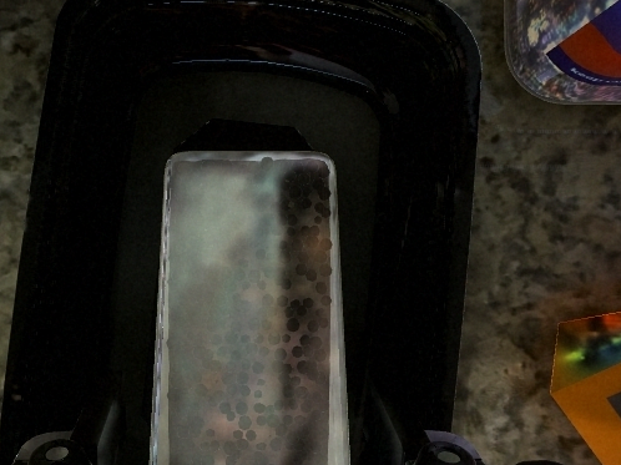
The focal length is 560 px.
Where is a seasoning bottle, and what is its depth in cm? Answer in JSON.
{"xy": [268, 402], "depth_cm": 15.3}
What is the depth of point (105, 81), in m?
0.213
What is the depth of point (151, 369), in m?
0.225
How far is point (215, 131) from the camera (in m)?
0.230
